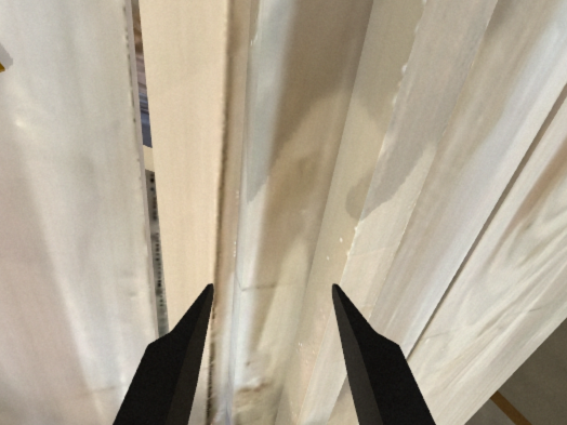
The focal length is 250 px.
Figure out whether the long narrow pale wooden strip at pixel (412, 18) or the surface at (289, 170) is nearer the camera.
the long narrow pale wooden strip at pixel (412, 18)
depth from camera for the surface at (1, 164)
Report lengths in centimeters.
10.4 centimeters
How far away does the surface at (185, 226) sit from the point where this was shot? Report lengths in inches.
5.9 inches
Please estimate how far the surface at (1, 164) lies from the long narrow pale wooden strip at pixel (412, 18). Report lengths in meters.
0.178 meters
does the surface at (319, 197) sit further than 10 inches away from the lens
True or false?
false
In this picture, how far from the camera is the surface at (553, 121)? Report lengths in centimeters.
20.4 centimeters
